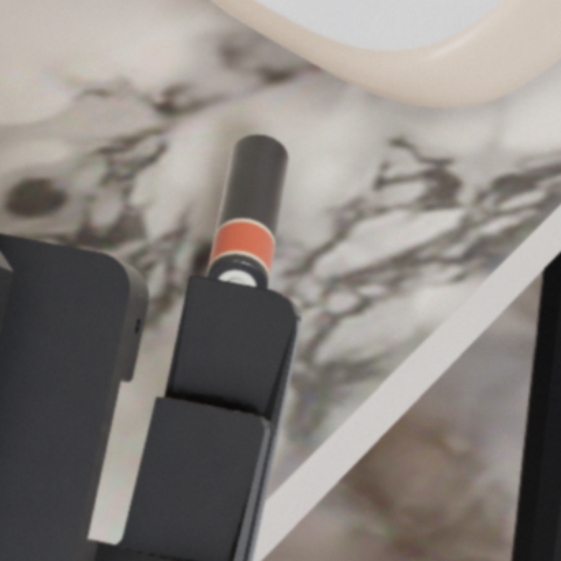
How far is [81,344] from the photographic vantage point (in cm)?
35.7

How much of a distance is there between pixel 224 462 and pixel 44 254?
0.047 m

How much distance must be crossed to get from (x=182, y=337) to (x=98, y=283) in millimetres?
30

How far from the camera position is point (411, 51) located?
54.1 cm

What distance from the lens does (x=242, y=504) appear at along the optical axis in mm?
372

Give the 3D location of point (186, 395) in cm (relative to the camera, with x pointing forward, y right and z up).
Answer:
(38.2, -1.6, -2.0)

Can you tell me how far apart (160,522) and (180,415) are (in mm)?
18

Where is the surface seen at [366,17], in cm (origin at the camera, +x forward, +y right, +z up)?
(55.1, 2.1, 6.5)

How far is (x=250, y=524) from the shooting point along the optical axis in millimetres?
376

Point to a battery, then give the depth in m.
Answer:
[239,225], 0.506 m

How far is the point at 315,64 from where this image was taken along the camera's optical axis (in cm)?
57.7

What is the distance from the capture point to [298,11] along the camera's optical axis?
55.8 centimetres

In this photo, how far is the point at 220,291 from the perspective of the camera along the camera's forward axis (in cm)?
38.3

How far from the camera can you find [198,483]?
0.374 metres
